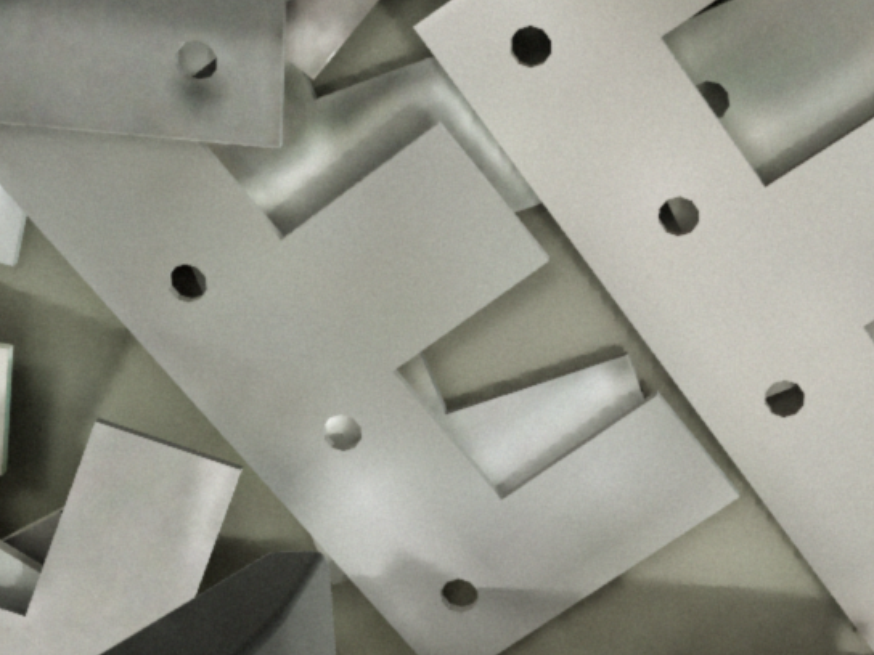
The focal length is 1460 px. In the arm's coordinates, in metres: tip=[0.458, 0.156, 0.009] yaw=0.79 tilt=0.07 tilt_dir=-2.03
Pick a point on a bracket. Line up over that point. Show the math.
Bracket: pixel (592, 121)
Spot straight below the gripper: (718, 281)
Error right in the picture ≈ -0.015 m
Error up in the picture ≈ 0.021 m
Picture right, in the arm's axes = (cos(yaw), sin(yaw)) = (cos(0.79), sin(0.79)) = (0.704, 0.710)
Picture up, in the arm's axes = (-sin(yaw), cos(yaw)) = (-0.710, 0.704)
Move = error right × picture right + error up × picture up = -0.015 × (0.704, 0.710) + 0.021 × (-0.710, 0.704) = (-0.025, 0.004) m
Target = tip + move = (0.458, 0.156) + (-0.025, 0.004) = (0.433, 0.160) m
Distance to move = √((-0.025)² + 0.004²) = 0.025 m
Already lined up (within 0.02 m)? 0.025 ≥ 0.02, so no
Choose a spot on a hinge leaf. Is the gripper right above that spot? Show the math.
Hinge leaf: pixel (426, 528)
Spot straight below the gripper: (718, 281)
Error right in the picture ≈ -0.039 m
Error up in the picture ≈ -0.033 m
Picture right, in the arm's axes = (cos(yaw), sin(yaw)) = (cos(0.79), sin(0.79)) = (0.704, 0.710)
Picture up, in the arm's axes = (-sin(yaw), cos(yaw)) = (-0.710, 0.704)
Move = error right × picture right + error up × picture up = -0.039 × (0.704, 0.710) + (-0.033) × (-0.710, 0.704) = (-0.004, -0.051) m
Target = tip + move = (0.458, 0.156) + (-0.004, -0.051) = (0.454, 0.105) m
Distance to move = √((-0.004)² + (-0.051)²) = 0.051 m
Lined up (within 0.02 m)? 0.051 ≥ 0.02, so no
